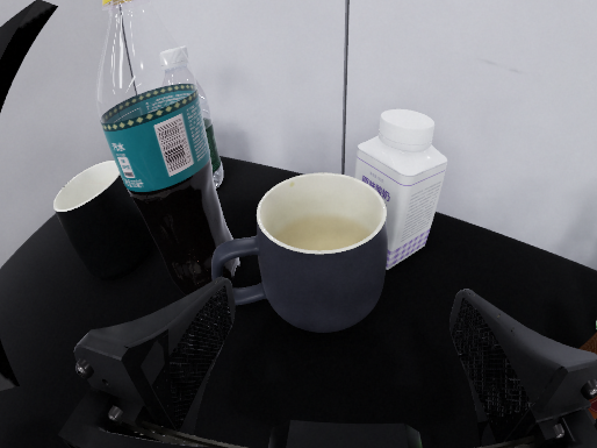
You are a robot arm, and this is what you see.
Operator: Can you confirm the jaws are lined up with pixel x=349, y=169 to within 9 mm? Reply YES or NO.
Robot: NO.
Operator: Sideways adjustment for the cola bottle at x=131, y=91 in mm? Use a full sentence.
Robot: The arm's lateral step to align the jaws with the cola bottle at x=131, y=91 is 102 mm left.
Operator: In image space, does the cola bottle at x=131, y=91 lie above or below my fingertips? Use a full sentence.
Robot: In the photo, the cola bottle at x=131, y=91 is above the fingertips.
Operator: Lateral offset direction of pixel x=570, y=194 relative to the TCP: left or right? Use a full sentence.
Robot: The side of the gripper that pixel x=570, y=194 is on is the right.
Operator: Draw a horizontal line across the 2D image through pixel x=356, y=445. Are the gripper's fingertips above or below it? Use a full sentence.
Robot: The gripper's fingertips appear above pixel x=356, y=445 in the 2D image.
